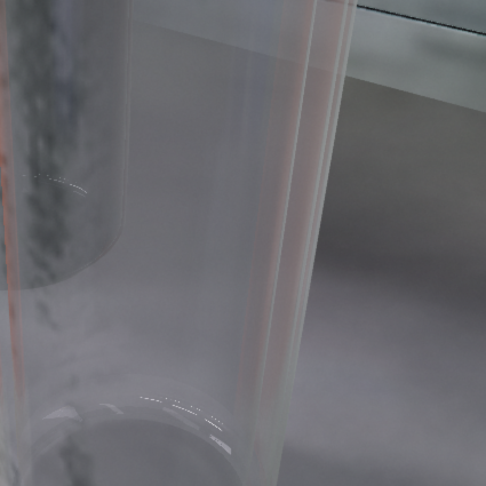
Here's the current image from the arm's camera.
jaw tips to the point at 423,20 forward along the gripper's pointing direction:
11.5 inches
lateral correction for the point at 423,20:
right
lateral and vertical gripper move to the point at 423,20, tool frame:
4.8 inches right, 0.6 inches down
